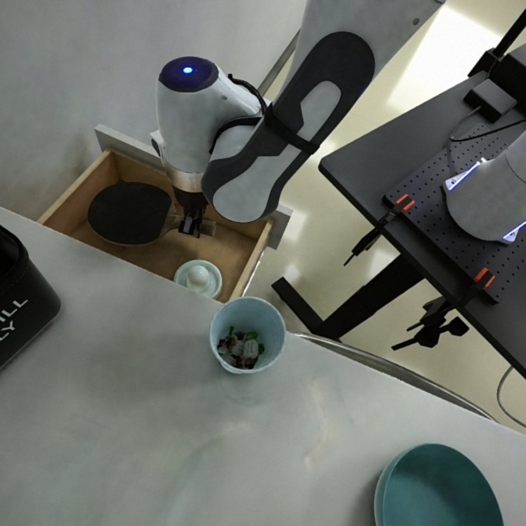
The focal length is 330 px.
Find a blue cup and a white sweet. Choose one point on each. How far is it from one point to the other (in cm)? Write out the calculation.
Blue cup: pixel (253, 317), depth ≈ 47.1 cm
White sweet: pixel (251, 347), depth ≈ 47.6 cm
Offset across the image ≈ 4.4 cm
Depth offset = 47.6 - 47.1 = 0.5 cm
Total distance = sqrt(offset across the image^2 + depth offset^2) = sqrt(4.4^2 + 0.5^2) = 4.4 cm
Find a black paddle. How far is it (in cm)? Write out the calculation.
Position in the image: (153, 209)
Edge pixels: (97, 234), (167, 193)
Size in pixels = sqrt((167 - 97)^2 + (234 - 193)^2) = 81 px
Physical size ≈ 16.1 cm
Distance from the camera = focal length * physical size / size in pixels = 330 * 16.1 / 81 = 65.6 cm
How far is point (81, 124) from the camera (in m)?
0.709
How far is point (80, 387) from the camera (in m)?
0.444
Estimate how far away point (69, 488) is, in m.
0.396
